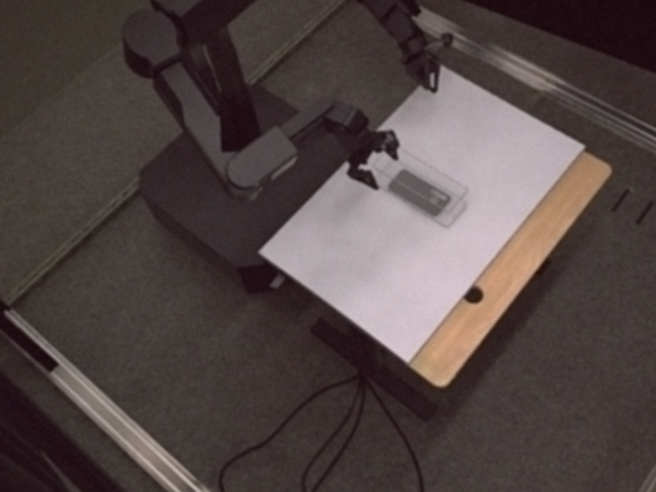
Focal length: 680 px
(1) Please report the distance between the lens and the clear plastic bin at (432,195).
A. 0.69 meters
B. 1.74 meters
C. 2.76 meters
D. 1.10 meters
Solution: B. 1.74 meters
(2) Relative to the camera, is point (623,6) farther off than point (527,479)?
A. No
B. Yes
Solution: B. Yes
(3) Estimate the distance from the camera to point (280,262).
A. 1.77 meters
B. 3.65 meters
Solution: A. 1.77 meters
(4) whats closer to the camera point (403,487) or point (169,231)
A. point (403,487)
B. point (169,231)
Solution: A. point (403,487)
(5) Point (159,143) or point (503,105): which one is farther away from the camera?
A. point (503,105)
B. point (159,143)
Solution: B. point (159,143)
(6) Tell me the distance between the clear plastic bin at (432,195) and point (159,143).
A. 1.45 meters
B. 2.83 meters
C. 0.75 meters
Solution: A. 1.45 meters
